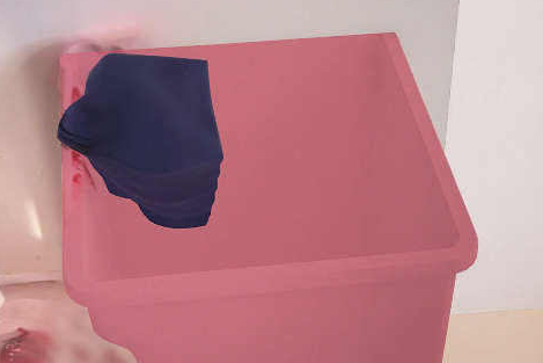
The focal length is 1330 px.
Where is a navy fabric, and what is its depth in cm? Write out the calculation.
Position in the image: (177, 137)
Endpoints: (56, 132), (222, 147)
Size in the image = √((222 − 56)² + (147 − 132)²) = 167 px
Physical size ≈ 14.1 cm
Distance from the camera = focal length × physical size / size in the image = 1330 × 14.1 / 167 = 112.3 cm
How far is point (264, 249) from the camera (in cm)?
142.3
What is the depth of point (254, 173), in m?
1.36
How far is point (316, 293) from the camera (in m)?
1.05
